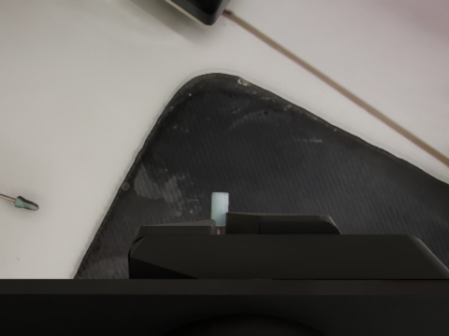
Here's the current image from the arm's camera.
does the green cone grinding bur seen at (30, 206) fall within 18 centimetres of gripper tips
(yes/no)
yes

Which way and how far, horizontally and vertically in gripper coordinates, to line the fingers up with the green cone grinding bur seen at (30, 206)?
10.1 centimetres to the left; 2.4 centimetres down

